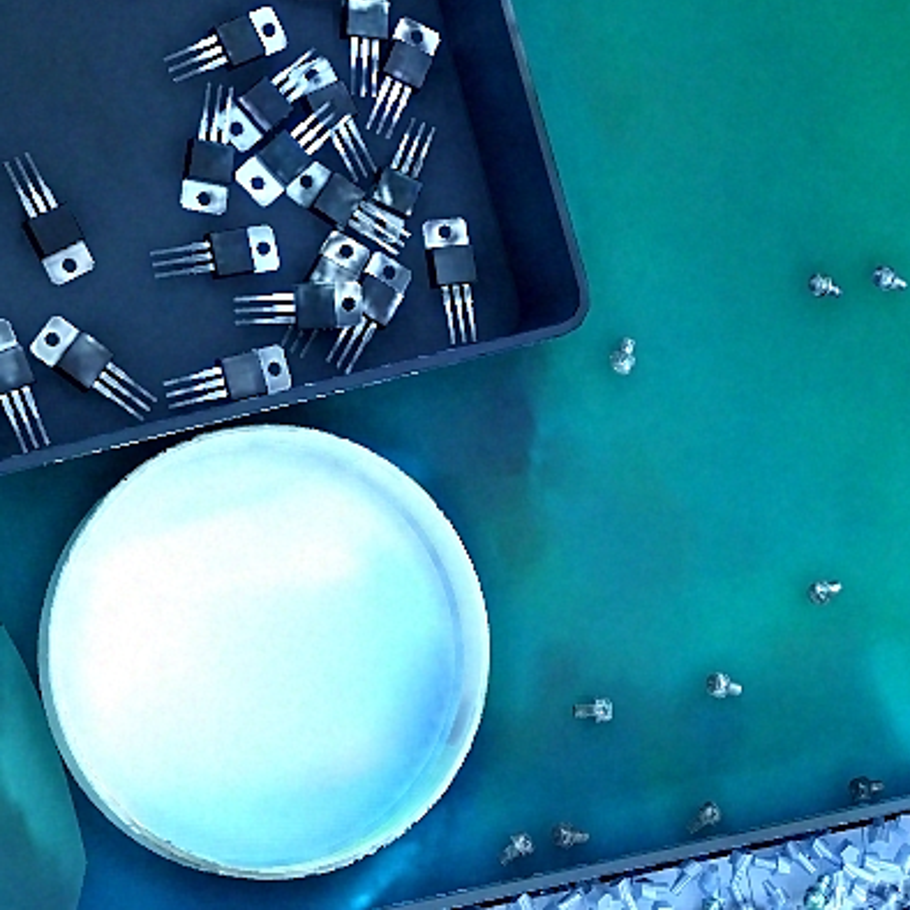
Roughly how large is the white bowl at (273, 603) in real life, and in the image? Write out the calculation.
Actual size ≈ 9.9 cm
Opposite edges: (263, 424), (263, 879)
Size in the image = 879 − 424 = 455 px
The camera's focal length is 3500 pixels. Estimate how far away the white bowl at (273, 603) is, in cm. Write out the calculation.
Depth = focal length × actual size / size in the image = 3500 × 9.9 / 455 = 76.2 cm
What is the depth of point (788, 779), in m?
0.812
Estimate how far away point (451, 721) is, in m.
0.779
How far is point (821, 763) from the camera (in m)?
0.816
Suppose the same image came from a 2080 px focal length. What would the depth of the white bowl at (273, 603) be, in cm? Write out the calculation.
Depth = focal length × actual size / size in the image = 2080 × 9.9 / 455 = 45.3 cm
